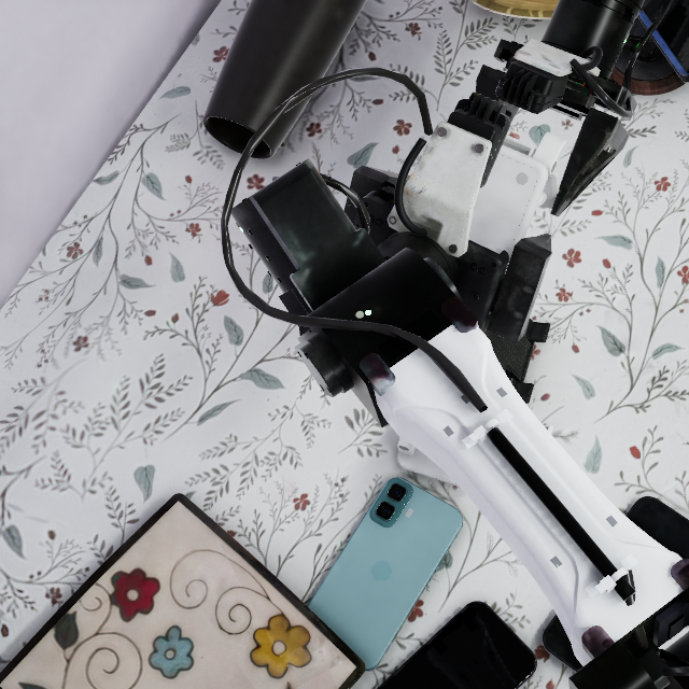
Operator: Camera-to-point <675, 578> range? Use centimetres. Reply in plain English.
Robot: Depth: 61.8 centimetres.
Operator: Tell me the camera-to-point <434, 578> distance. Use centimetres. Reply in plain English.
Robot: Estimated at 107.3 centimetres.
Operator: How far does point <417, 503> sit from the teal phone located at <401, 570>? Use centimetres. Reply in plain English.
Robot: Close to 5.6 centimetres.
